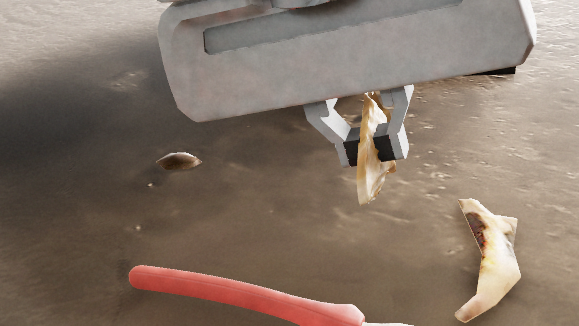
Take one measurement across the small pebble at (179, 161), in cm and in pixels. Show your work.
Real span ~ 3.2 cm
Endpoints: (156, 161), (202, 161)
Span in the image = 202 - 156 = 46 px
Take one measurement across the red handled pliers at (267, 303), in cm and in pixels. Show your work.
Real span ~ 1.3 cm
Endpoints: (266, 313), (271, 289)
Span in the image = sqrt((271 - 266)**2 + (313 - 289)**2) = 25 px
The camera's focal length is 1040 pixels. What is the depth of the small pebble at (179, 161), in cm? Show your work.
Distance from the camera = focal length * real span / span in the image = 1040 * 3.2 / 46 = 72.3 cm
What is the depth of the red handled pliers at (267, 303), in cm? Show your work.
Distance from the camera = focal length * real span / span in the image = 1040 * 1.3 / 25 = 54.1 cm
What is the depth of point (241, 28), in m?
0.561
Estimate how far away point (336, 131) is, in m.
0.582
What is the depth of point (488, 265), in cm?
57.7
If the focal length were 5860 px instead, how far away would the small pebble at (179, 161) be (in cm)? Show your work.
Distance from the camera = focal length * real span / span in the image = 5860 * 3.2 / 46 = 407.7 cm
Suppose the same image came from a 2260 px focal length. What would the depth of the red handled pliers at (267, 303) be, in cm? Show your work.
Distance from the camera = focal length * real span / span in the image = 2260 * 1.3 / 25 = 117.5 cm
